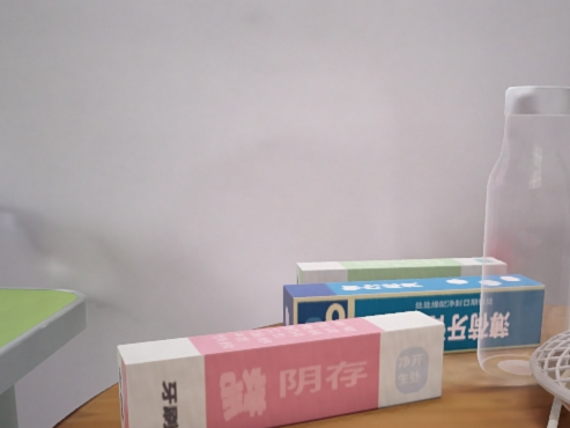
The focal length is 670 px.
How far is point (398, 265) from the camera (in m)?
0.613
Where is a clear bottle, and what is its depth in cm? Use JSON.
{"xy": [545, 122], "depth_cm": 45.5}
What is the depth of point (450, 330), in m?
0.539
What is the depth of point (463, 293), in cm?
53.4
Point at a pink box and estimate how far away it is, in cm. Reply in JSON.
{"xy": [365, 349], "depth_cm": 42.1}
